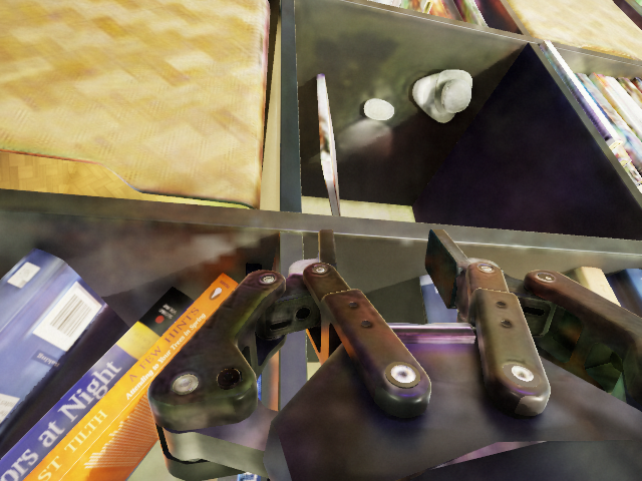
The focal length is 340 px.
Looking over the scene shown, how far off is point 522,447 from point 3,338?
0.27m

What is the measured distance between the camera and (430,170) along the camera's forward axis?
70.7 cm

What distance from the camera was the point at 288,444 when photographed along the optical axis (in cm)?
6.7

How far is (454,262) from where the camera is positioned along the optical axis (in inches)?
5.30

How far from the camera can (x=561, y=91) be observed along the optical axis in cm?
43.1

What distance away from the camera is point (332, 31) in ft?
1.52

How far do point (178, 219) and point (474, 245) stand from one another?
214 millimetres

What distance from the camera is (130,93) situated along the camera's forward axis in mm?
273

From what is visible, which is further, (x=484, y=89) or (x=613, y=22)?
(x=613, y=22)

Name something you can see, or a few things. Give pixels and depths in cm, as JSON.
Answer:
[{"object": "paperback", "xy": [334, 189], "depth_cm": 46.3}, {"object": "stone", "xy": [457, 93], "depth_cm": 50.1}]

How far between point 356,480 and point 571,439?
44mm

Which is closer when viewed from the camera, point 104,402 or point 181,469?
point 181,469

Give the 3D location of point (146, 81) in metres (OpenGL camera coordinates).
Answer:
(-0.144, 0.131, -0.285)

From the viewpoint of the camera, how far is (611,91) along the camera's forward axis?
517 mm

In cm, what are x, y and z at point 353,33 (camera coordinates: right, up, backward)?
(4.4, 28.0, -46.6)

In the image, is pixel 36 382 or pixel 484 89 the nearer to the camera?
pixel 36 382

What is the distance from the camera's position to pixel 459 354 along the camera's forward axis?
8.9cm

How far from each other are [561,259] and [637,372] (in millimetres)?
248
